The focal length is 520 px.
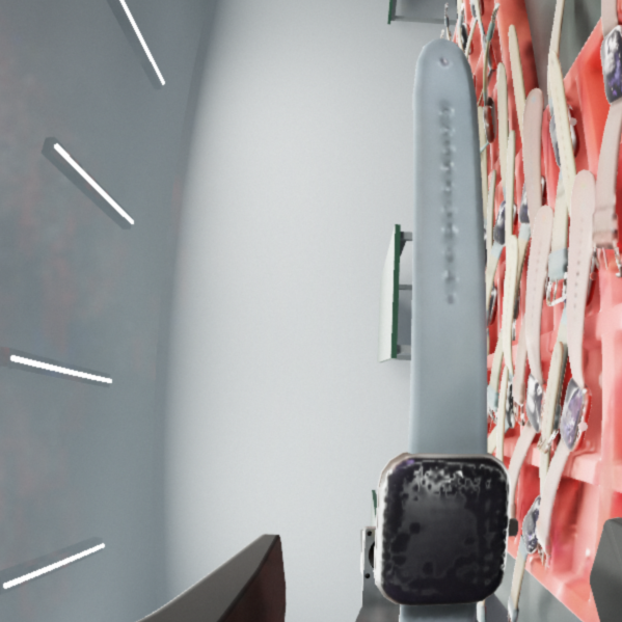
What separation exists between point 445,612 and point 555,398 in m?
0.22

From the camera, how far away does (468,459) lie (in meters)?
0.13

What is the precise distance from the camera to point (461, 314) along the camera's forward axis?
0.14 metres

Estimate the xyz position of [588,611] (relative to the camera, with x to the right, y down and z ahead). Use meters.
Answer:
(0.152, 0.172, 0.233)

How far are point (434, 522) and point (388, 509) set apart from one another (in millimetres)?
12

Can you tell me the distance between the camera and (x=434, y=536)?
0.12 metres

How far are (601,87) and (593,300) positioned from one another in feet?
0.45

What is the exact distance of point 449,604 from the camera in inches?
4.73

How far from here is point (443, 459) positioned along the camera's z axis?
126 mm

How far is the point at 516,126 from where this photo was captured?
441 millimetres

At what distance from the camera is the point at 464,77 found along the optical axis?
0.15 m

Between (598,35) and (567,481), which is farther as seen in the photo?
(567,481)

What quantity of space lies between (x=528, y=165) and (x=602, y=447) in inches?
8.69

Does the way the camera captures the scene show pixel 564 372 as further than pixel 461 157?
Yes

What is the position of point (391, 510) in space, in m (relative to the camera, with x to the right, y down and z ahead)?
(0.020, 0.050, 0.124)

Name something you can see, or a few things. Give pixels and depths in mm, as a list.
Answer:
- cream watch (567, 168): 296 mm

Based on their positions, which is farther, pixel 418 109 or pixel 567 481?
pixel 567 481

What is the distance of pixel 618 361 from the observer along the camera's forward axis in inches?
9.59
